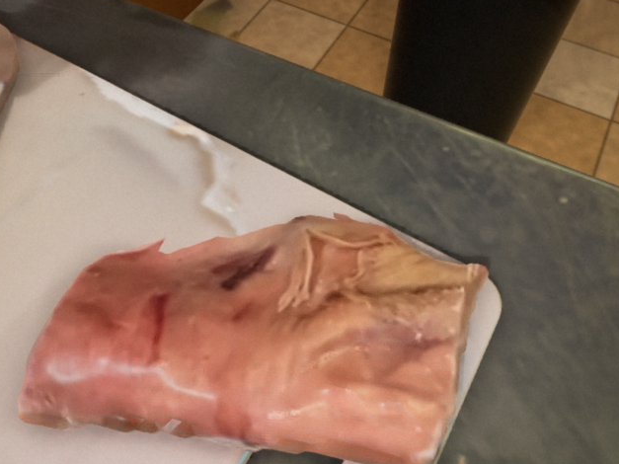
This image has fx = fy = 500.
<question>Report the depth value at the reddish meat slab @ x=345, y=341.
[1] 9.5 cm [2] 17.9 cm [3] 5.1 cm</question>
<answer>2</answer>
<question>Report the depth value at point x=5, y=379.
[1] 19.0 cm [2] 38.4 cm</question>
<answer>1</answer>
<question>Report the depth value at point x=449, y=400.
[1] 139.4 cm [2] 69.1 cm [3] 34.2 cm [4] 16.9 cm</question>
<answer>4</answer>
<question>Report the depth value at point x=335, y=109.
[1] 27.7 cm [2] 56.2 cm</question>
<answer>1</answer>
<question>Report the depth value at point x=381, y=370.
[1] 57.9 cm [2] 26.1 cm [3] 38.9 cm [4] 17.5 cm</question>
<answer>4</answer>
